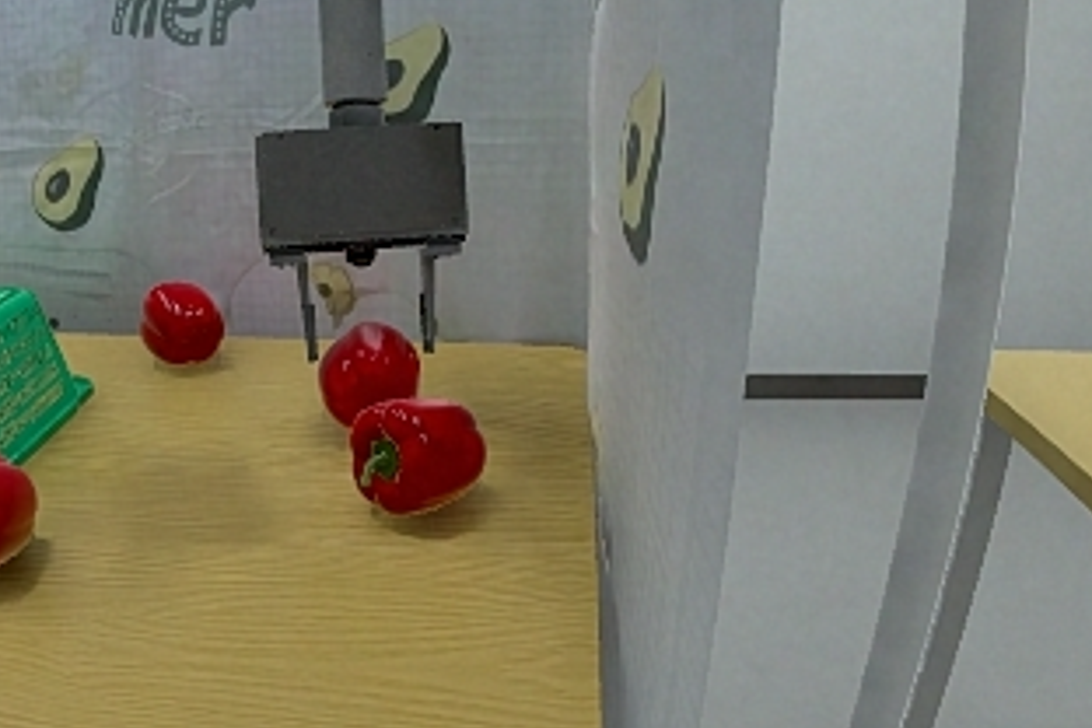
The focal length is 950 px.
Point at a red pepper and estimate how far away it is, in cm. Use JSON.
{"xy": [421, 442], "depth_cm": 56.1}
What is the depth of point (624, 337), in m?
0.49
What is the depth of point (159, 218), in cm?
92.3
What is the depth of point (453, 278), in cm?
91.1
